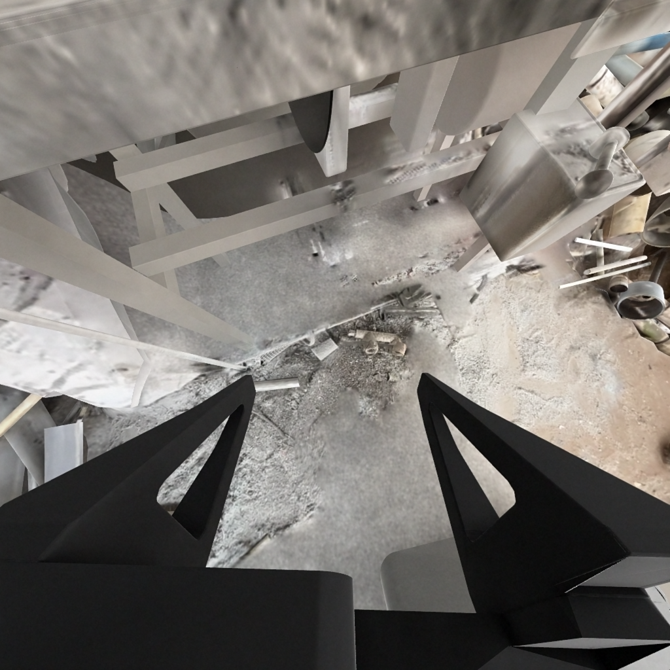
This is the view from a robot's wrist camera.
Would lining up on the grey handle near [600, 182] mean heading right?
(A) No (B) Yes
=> B
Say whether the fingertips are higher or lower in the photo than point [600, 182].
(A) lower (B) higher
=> A
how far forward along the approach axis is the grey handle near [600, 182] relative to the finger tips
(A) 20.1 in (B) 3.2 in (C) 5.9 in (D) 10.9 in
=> C
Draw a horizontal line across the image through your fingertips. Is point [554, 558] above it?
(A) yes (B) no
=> B
